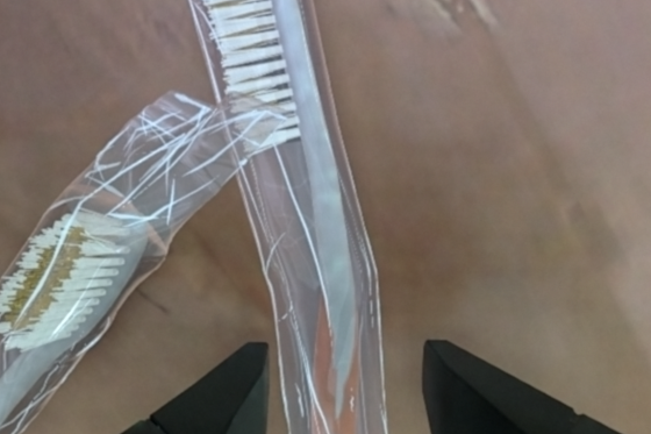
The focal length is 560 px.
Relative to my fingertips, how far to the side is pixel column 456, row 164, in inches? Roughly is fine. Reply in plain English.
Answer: It comes to 1 in to the right.
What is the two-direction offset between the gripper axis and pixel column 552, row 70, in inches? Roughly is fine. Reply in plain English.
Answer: 2 in to the right and 2 in up, roughly.
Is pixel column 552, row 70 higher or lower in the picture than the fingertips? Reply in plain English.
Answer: In the picture, pixel column 552, row 70 appears higher than the fingertips.
